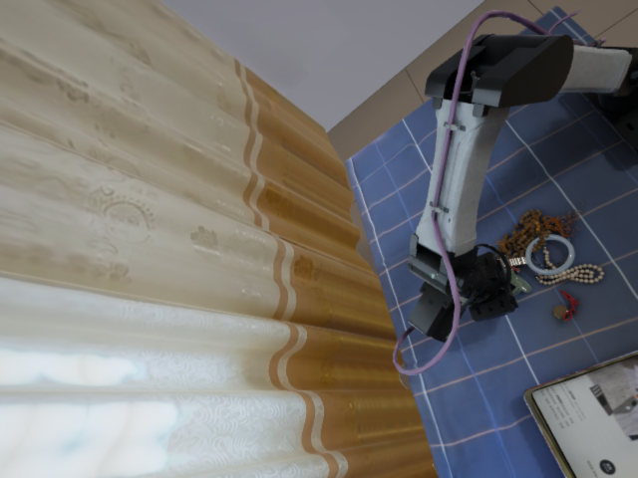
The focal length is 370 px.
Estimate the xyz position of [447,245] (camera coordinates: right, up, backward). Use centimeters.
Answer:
(15.6, -0.8, -44.6)

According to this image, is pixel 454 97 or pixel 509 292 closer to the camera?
pixel 454 97

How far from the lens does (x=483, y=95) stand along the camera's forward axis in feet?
1.166

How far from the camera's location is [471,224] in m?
0.451

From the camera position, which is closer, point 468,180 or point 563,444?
point 468,180

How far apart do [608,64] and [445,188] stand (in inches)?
11.66

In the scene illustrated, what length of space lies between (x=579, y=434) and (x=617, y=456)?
0.156ft

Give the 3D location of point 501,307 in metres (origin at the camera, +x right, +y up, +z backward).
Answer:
(0.286, -0.107, -0.575)

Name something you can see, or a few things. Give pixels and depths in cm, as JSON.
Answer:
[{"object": "red cord pendant", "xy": [559, 315], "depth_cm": 62.5}, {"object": "brown wooden prayer beads", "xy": [540, 233], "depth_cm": 66.2}, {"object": "white jade bangle", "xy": [572, 252], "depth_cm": 62.5}, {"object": "metal tin box", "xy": [563, 460], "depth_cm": 56.1}, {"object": "beige bead necklace", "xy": [595, 267], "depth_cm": 61.0}]

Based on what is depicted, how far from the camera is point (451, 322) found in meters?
0.533

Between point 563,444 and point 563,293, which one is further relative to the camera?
point 563,293

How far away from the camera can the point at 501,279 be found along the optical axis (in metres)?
0.588

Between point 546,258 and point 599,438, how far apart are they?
28.5 centimetres

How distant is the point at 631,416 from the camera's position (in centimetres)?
53.2

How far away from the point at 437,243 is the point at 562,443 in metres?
0.404

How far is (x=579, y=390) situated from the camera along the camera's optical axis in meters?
0.579

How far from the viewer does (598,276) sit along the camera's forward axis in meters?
0.603

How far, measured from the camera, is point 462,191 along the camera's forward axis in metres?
0.416
